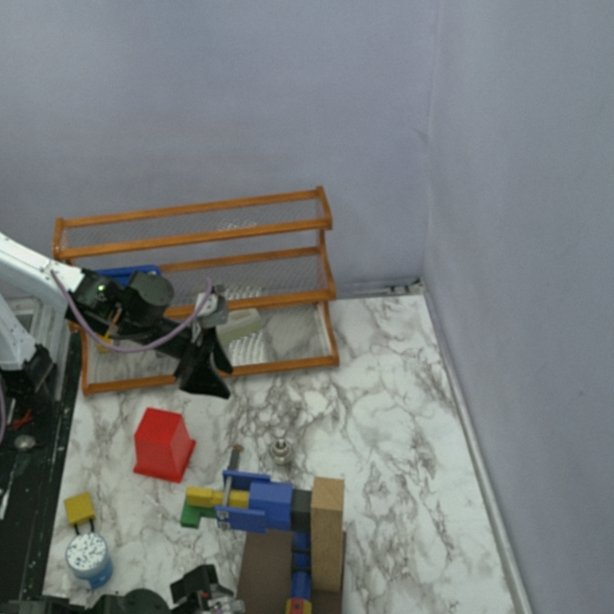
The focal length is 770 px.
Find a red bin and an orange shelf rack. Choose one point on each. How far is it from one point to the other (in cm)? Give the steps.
Red bin: pixel (170, 457), depth ≈ 128.3 cm
Orange shelf rack: pixel (289, 272), depth ≈ 145.2 cm
Offset across the image ≈ 37.6 cm
Depth offset = 145.2 - 128.3 = 16.9 cm
Straight-line distance = √(offset across the image² + depth offset²) = √(37.6² + 16.9²) = 41.2 cm
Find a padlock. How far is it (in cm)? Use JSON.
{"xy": [80, 505], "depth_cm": 127.4}
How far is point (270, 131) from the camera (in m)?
1.39
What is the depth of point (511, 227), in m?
1.01
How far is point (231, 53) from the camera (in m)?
1.28
